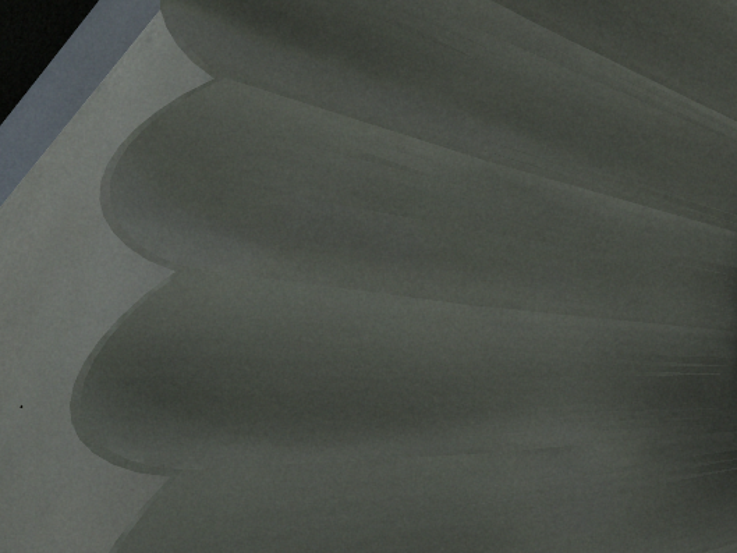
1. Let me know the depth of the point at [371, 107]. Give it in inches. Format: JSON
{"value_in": 6.3}
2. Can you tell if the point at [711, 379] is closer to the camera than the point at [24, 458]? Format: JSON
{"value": true}
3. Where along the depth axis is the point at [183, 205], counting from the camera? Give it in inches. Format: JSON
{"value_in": 6.4}
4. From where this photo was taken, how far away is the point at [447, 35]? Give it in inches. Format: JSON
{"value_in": 6.4}
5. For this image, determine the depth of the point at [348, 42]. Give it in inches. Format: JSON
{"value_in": 6.5}
